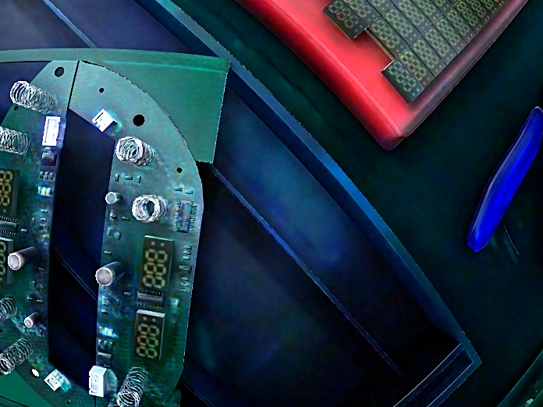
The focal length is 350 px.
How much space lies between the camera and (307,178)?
161mm

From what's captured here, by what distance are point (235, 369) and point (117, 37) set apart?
0.179m

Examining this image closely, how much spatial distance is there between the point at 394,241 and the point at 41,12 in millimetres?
212

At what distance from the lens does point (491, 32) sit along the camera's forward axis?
153mm

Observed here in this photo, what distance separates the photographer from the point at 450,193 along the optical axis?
17.6cm

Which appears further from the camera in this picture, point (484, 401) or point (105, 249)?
point (484, 401)

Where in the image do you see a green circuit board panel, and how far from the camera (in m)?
(155, 200), 0.102 m

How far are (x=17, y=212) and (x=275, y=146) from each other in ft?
0.382

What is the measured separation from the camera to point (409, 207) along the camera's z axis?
6.82 inches

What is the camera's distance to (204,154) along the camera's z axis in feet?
0.402

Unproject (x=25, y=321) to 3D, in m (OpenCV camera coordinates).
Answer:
(-0.096, 0.046, 0.106)

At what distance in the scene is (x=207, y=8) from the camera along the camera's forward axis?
0.157 metres

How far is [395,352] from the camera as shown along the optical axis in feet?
0.564

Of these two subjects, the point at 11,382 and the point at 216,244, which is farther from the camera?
the point at 11,382

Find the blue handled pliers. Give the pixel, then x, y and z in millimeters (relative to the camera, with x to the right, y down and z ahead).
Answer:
(509, 180), at (137, -15, 168)

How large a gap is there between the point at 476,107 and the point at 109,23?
0.676 feet

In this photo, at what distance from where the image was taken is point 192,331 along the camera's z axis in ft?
0.521

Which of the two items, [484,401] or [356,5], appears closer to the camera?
[356,5]

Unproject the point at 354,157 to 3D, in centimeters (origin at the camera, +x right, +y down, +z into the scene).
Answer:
(4.1, -2.3, 16.8)
